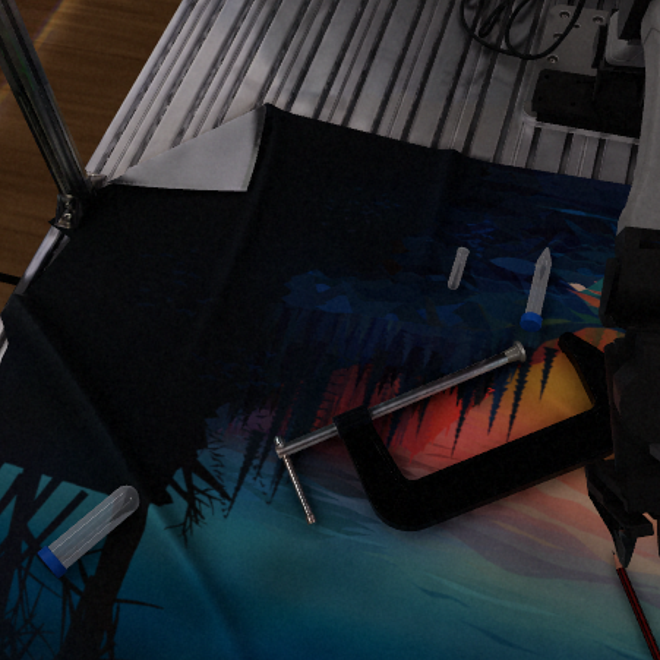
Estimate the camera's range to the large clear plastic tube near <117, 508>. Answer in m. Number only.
0.931

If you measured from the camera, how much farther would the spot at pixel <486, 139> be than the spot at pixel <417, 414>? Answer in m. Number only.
0.204

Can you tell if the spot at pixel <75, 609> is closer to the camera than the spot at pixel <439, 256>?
yes

